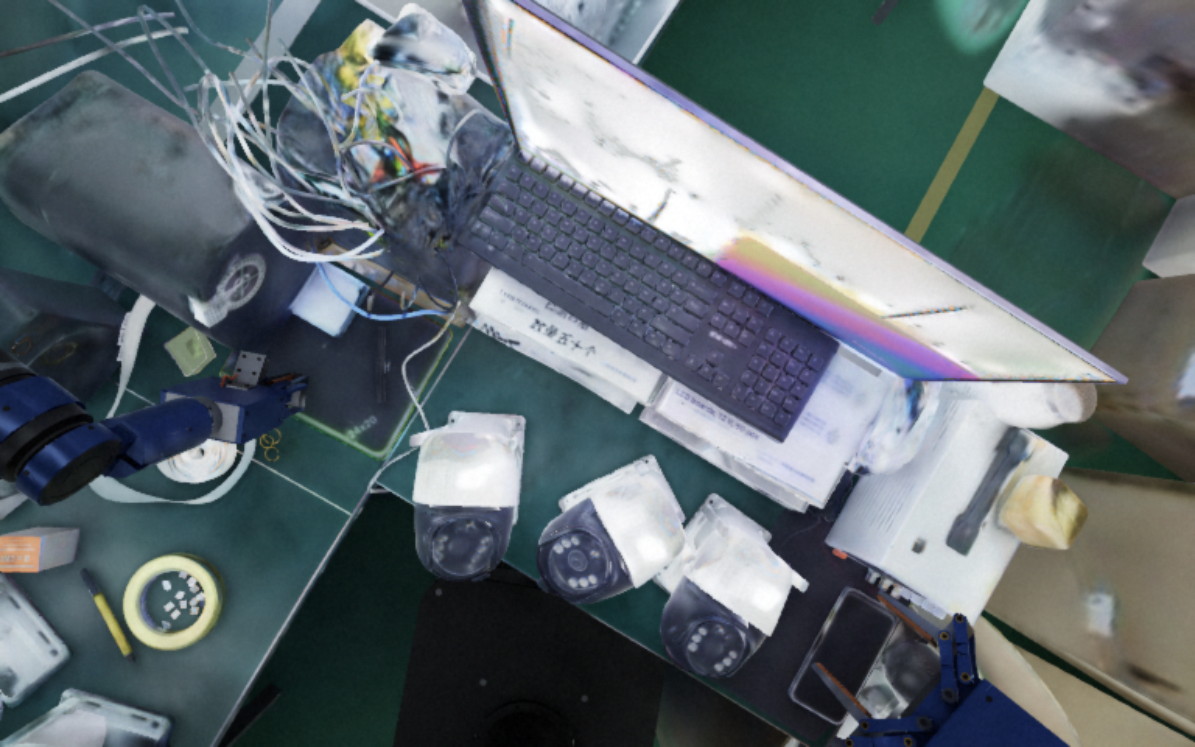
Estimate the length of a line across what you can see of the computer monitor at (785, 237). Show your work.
Physical span ≈ 55.7 cm
Edge pixels: (476, 42), (1014, 382)
Span in pixels = √((1014 - 476)² + (382 - 42)²) = 636 px
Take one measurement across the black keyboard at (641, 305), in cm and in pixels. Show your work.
Physical span ≈ 13.8 cm
Edge pixels: (617, 344), (680, 244)
Span in pixels = √((680 - 617)² + (344 - 244)²) = 118 px
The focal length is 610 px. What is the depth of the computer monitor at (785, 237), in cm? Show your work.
Depth = focal length · physical span / span in pixels = 610 · 55.7 / 636 = 53.4 cm
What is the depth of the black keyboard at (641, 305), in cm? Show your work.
Depth = focal length · physical span / span in pixels = 610 · 13.8 / 118 = 71.3 cm
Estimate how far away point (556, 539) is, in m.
0.645
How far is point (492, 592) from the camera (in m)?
1.157
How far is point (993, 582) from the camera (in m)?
0.673
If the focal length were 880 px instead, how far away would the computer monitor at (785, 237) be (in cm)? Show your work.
Depth = focal length · physical span / span in pixels = 880 · 55.7 / 636 = 77.1 cm
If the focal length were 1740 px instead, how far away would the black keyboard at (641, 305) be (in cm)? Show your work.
Depth = focal length · physical span / span in pixels = 1740 · 13.8 / 118 = 203.5 cm
